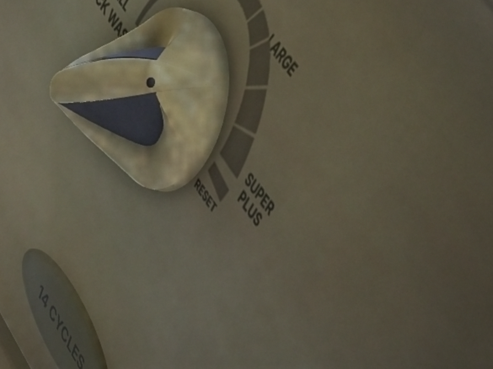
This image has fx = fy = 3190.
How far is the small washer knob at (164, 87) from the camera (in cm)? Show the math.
Real span ≈ 3.7 cm
Edge pixels: (100, 149), (220, 35)
Span in pixels = sqrt((220 - 100)^2 + (149 - 35)^2) = 166 px
Depth = focal length * real span / span in pixels = 3190 * 3.7 / 166 = 71.1 cm
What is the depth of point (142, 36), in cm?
68.6
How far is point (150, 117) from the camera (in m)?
0.67
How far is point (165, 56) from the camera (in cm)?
66.4
